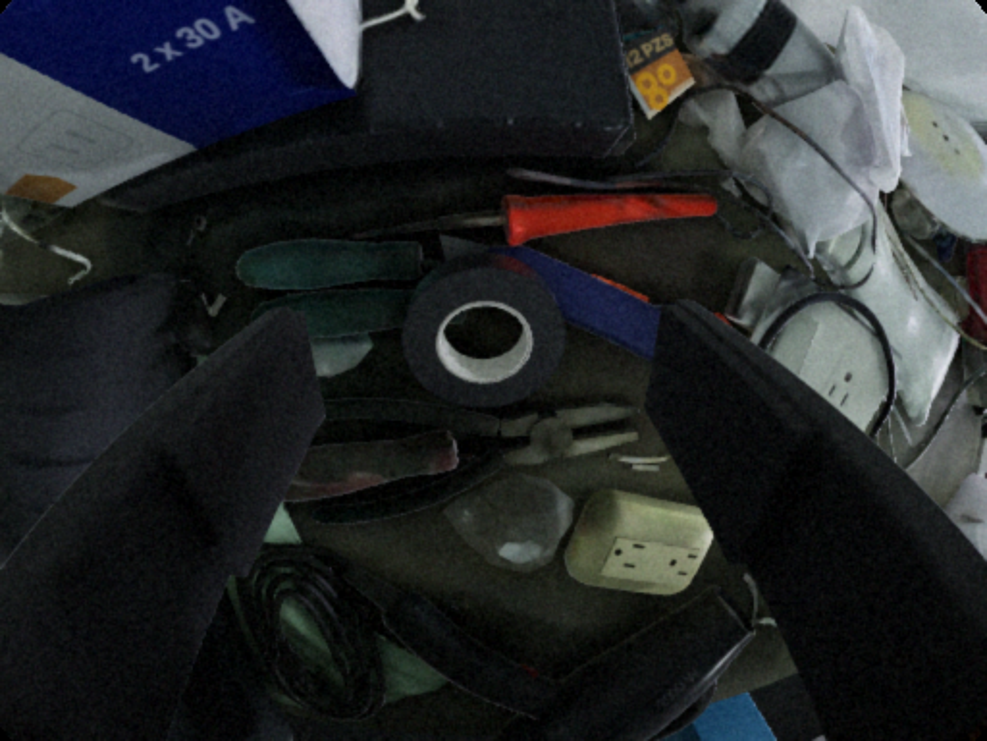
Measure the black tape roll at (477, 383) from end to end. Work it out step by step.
Real size ≈ 7.7 cm
Opposite edges: (403, 329), (564, 329)
Size in pixels = 564 - 403 = 161 px
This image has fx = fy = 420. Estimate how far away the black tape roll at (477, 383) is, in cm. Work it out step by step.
Depth = focal length × real size / size in pixels = 420 × 7.7 / 161 = 20.1 cm
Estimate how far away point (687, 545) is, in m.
0.229
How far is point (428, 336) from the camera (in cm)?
19.9
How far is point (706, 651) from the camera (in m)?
0.202
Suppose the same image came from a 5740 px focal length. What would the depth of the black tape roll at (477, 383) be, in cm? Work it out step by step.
Depth = focal length × real size / size in pixels = 5740 × 7.7 / 161 = 274.5 cm
